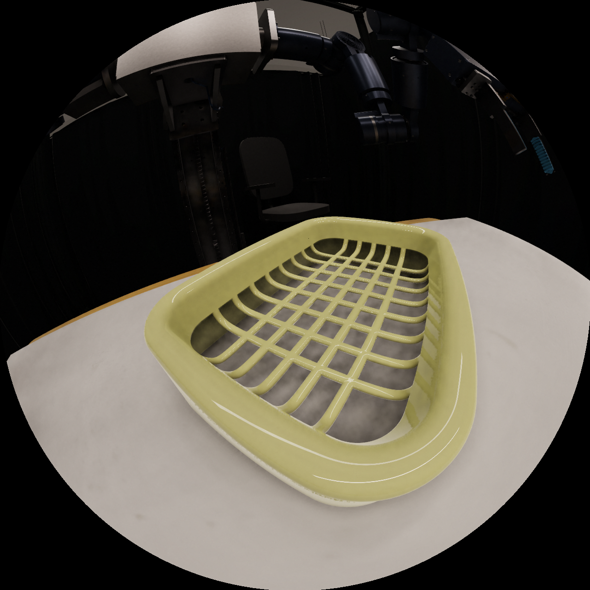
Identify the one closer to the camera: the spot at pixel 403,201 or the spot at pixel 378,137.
The spot at pixel 378,137
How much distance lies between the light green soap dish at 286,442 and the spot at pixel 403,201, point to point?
1825 mm
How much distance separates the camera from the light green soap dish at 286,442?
21 mm
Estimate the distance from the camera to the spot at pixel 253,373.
70 mm
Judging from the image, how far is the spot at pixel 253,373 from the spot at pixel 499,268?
202 mm
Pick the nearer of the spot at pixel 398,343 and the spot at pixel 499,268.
The spot at pixel 398,343
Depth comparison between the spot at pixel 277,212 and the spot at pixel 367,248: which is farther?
The spot at pixel 277,212
